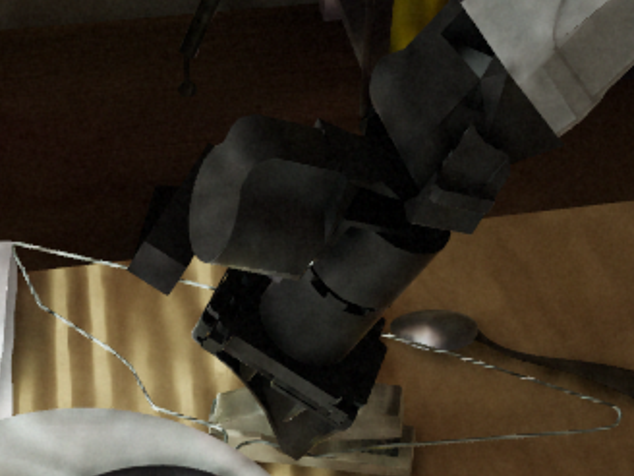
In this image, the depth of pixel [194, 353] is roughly ninety centimetres.
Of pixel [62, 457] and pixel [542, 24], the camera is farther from pixel [62, 457].
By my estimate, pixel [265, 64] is two hundred forty-eight centimetres from the camera.
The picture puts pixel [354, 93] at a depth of two hundred forty-two centimetres.
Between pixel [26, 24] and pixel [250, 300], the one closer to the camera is pixel [250, 300].
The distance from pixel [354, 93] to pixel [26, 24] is sixty-eight centimetres.
